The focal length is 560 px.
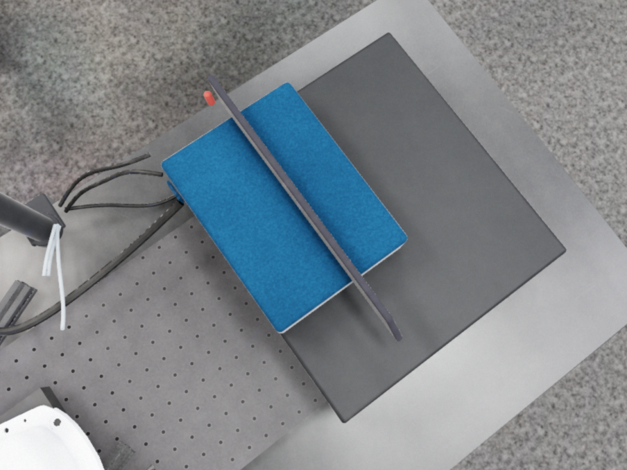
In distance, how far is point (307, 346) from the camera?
632mm

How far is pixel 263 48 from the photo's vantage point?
1.630m

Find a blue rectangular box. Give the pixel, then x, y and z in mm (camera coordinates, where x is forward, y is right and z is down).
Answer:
(248, 233), at (606, -70, -1)

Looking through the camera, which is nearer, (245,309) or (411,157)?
(411,157)

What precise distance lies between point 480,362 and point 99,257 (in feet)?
1.741

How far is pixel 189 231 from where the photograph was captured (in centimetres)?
75.9

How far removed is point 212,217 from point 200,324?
0.622ft

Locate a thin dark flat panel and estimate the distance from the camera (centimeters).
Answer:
(268,157), 59.8 centimeters

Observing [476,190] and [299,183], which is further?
[476,190]

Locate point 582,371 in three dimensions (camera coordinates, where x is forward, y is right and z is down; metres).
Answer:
(1.474, 0.713, 0.363)

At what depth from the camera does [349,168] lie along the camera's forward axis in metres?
0.624

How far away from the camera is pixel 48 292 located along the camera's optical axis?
75.0cm

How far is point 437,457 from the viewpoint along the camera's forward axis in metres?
0.722

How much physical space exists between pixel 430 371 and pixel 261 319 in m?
0.235

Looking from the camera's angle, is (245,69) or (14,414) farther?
(245,69)

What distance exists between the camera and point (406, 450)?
0.723 metres

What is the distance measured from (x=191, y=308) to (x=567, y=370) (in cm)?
50.9

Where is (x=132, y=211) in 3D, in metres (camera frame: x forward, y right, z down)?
(0.774, -0.248, -0.033)

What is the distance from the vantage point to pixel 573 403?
1.458 meters
